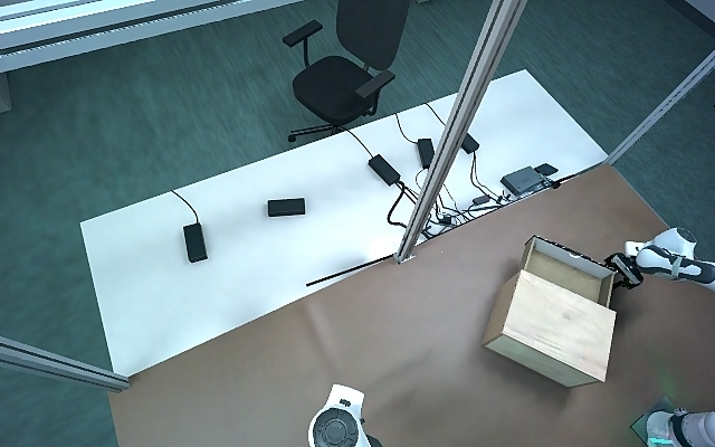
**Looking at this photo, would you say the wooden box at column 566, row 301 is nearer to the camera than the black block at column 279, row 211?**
yes

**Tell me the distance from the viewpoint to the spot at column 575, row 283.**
roughly 1.53 metres

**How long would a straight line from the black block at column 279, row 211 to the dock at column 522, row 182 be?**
roughly 1.12 metres

